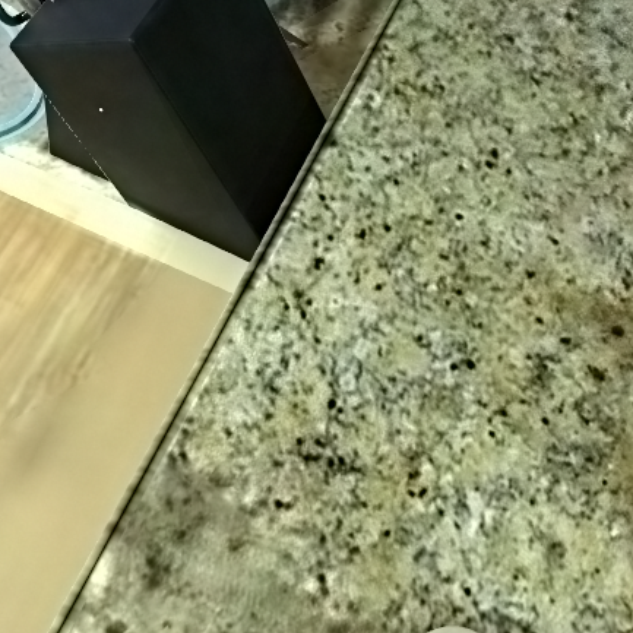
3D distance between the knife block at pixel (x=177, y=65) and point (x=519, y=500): 34.0 cm
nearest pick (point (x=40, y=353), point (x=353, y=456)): Point (x=353, y=456)
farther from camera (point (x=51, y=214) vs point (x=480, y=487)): Point (x=51, y=214)
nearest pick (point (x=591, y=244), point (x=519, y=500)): Point (x=519, y=500)
